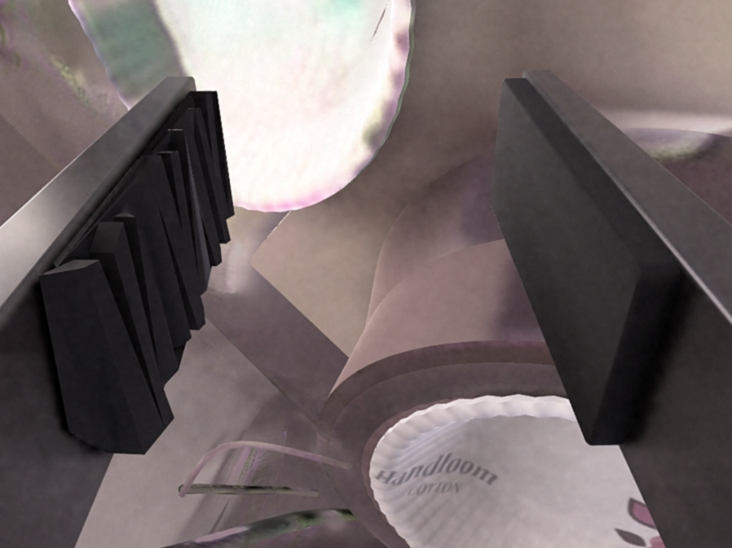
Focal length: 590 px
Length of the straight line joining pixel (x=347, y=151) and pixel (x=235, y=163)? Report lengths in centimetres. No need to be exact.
About 7 cm
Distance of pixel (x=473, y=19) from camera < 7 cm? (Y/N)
N
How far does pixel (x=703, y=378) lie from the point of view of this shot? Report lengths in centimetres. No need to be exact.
About 4 cm
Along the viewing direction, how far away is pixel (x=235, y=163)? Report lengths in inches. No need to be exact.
About 9 in
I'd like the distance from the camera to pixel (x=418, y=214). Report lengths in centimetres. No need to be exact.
About 23 cm
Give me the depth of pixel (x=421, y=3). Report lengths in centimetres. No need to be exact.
About 18 cm
